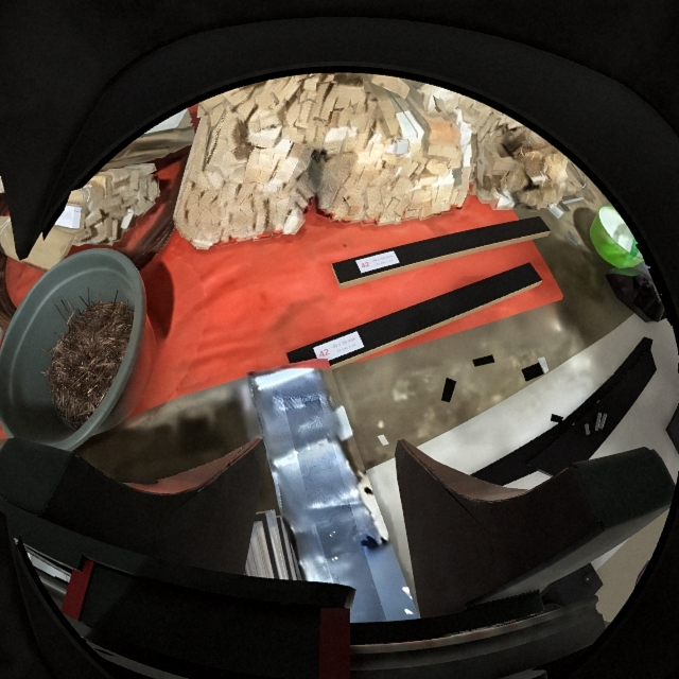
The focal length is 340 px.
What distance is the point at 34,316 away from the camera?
400 mm

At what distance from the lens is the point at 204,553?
74mm

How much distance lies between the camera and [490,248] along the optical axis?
0.52 m

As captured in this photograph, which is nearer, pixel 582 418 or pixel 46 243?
pixel 582 418

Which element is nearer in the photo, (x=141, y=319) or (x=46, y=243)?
(x=141, y=319)

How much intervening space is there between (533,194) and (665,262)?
2.313 ft

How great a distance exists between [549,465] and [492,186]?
49.6cm

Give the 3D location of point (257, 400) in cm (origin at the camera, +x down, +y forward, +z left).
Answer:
(7.5, 40.0, 10.1)

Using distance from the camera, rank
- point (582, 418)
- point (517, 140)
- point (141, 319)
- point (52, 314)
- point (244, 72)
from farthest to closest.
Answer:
point (517, 140) > point (52, 314) > point (582, 418) > point (141, 319) > point (244, 72)

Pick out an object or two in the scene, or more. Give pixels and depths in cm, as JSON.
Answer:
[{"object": "black wooden slat", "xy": [425, 320], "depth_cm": 45.3}, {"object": "grey basin", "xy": [19, 405], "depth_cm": 33.7}, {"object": "black edging strip", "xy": [572, 447], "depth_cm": 37.1}]

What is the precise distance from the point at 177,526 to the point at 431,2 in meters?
0.09

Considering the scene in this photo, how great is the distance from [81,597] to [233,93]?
0.44 m

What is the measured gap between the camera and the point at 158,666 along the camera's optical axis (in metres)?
0.02

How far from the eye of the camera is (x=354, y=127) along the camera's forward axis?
1.314ft

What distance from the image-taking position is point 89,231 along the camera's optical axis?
17.88 inches

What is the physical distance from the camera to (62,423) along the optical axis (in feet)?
1.27

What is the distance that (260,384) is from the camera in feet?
1.33

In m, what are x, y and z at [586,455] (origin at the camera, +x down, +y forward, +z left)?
(0.162, 0.364, -0.345)
